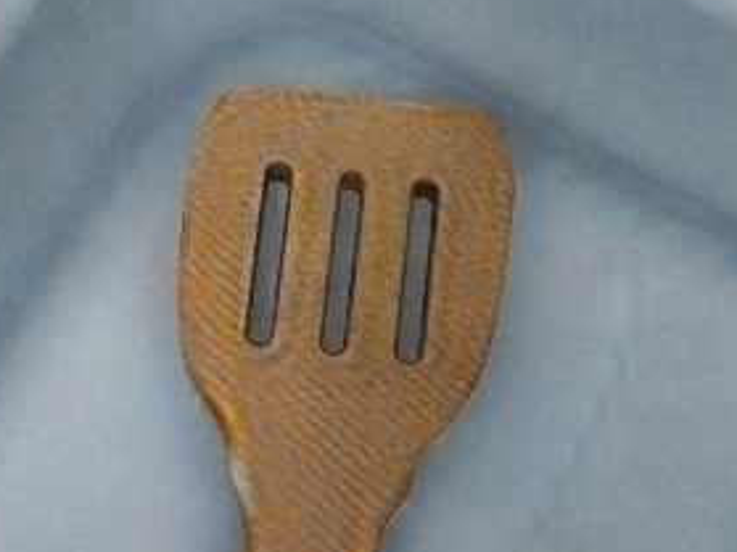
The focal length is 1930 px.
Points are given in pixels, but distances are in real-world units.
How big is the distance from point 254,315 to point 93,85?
0.039 metres

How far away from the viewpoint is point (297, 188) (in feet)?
0.852

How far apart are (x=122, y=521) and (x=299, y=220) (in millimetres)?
46

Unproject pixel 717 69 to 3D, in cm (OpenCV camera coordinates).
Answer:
(4.1, -2.4, 23.0)

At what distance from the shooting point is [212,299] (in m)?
0.254

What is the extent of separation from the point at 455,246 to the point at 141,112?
0.155 feet

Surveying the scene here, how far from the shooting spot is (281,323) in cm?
25.4

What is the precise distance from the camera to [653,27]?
229mm

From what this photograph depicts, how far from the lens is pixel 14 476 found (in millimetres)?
253

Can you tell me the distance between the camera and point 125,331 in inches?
10.22

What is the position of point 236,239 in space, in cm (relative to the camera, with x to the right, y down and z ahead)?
(-1.8, -0.5, 25.7)

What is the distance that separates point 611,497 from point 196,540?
5.6 centimetres

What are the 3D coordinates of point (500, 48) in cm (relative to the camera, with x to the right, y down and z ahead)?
(1.7, -3.0, 25.4)

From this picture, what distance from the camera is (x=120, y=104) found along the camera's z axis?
25.7 cm

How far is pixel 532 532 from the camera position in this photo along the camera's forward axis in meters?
0.256

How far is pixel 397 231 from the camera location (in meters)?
0.259
